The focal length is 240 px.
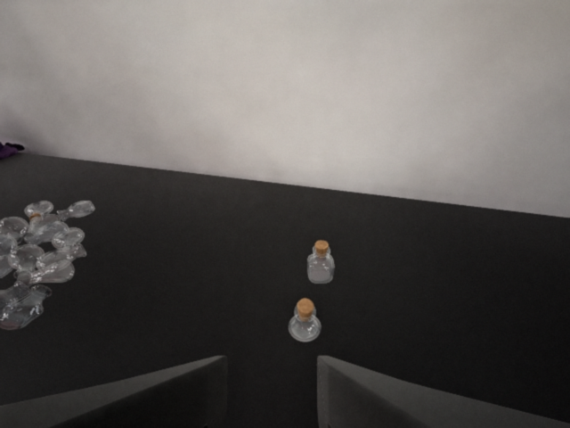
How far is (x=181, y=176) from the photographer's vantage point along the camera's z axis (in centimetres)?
29.5

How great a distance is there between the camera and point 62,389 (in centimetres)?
10.9

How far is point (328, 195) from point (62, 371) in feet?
0.72

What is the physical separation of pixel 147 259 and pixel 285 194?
135mm

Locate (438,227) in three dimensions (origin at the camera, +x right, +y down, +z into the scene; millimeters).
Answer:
(125, 11, 196)

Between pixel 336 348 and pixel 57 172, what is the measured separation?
0.40 m

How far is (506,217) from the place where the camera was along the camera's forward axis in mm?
204

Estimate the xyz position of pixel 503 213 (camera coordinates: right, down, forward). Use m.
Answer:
(0.190, 0.000, 0.209)

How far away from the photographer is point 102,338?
0.13 m

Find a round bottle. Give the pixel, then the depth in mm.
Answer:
(24, 260), 162 mm

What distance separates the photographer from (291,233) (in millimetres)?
196

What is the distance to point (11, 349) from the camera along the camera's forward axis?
0.410ft

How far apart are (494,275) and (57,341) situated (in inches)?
10.15

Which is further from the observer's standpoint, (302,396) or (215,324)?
(215,324)

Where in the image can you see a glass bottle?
(49, 229)

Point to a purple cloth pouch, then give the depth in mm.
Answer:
(10, 149), 379 mm

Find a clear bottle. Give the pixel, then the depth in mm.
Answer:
[317,271], 144 mm

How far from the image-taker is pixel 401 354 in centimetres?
11.6

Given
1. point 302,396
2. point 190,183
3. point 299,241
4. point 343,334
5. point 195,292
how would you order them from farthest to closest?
point 190,183 > point 299,241 > point 195,292 > point 343,334 > point 302,396

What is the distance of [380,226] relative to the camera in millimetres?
199

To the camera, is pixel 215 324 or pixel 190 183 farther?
pixel 190 183
